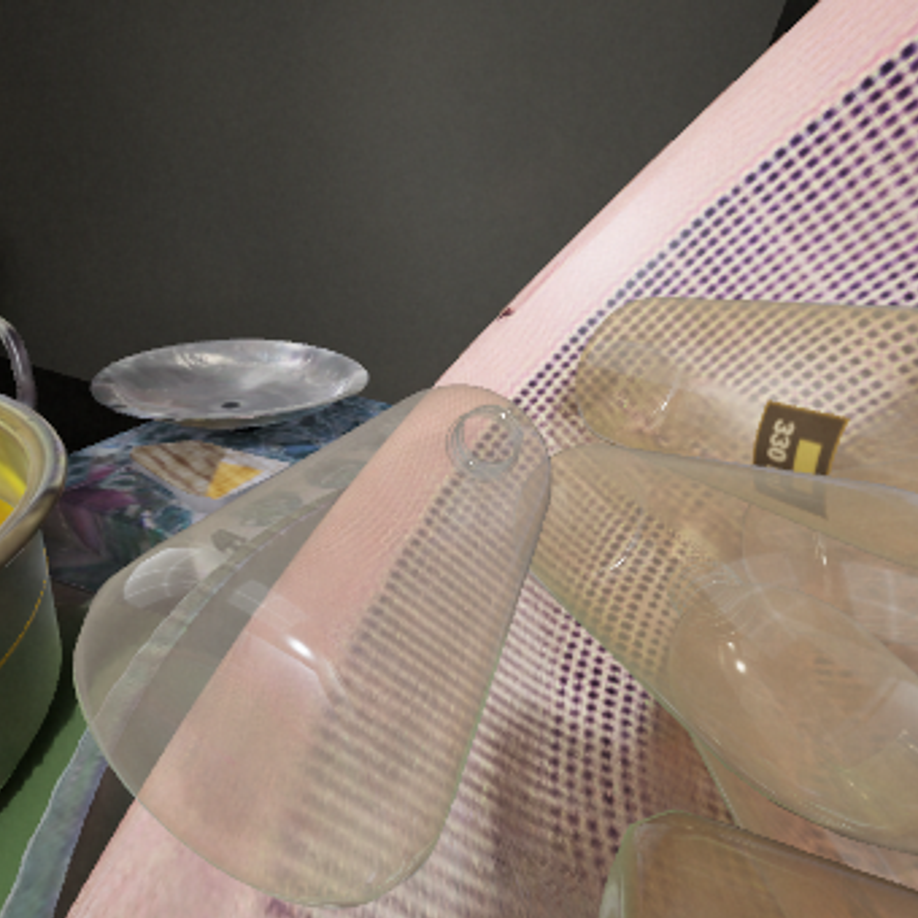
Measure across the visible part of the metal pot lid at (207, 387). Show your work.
True size: about 24.9 cm
Endpoints: (92, 387), (363, 387)
Size in pixels = 363 - 92 = 271 px
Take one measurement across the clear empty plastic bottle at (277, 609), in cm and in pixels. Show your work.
True size: about 5.5 cm
Endpoints: (132, 563), (493, 679)
Size in pixels = sqrt((493 - 132)^2 + (679 - 563)^2) = 379 px
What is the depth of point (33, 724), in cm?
22.5
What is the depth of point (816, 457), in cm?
12.0
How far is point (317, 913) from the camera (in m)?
0.09
